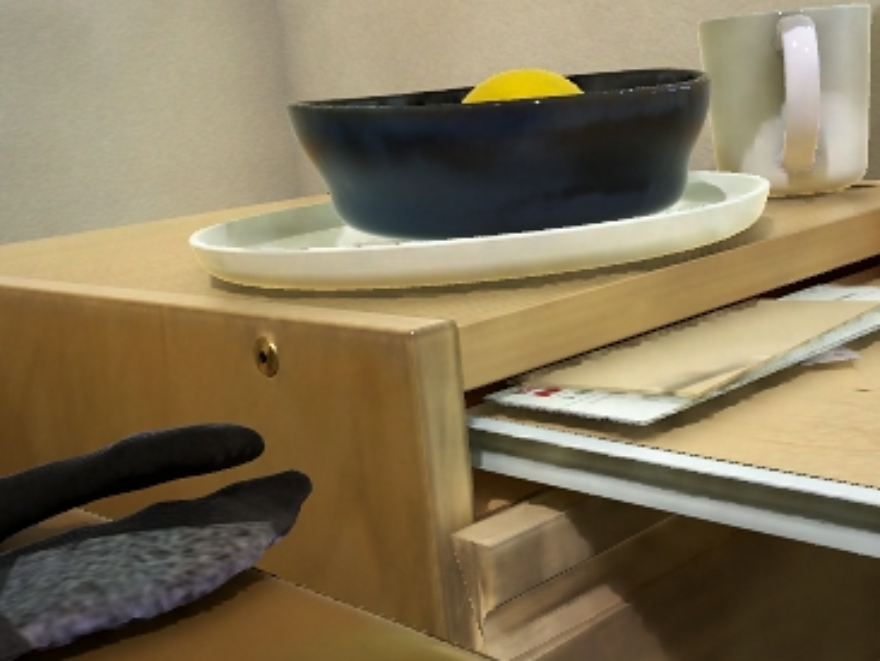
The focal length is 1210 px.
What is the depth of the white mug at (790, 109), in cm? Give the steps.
Real size ≈ 9.8 cm
Opposite edges: (782, 10), (799, 199)
Size in pixels = √((799 - 782)² + (199 - 10)²) = 190 px
Depth = focal length · real size / size in pixels = 1210 · 9.8 / 190 = 62.4 cm
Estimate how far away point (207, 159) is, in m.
1.155
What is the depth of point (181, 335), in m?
0.470
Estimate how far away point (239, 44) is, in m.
1.177
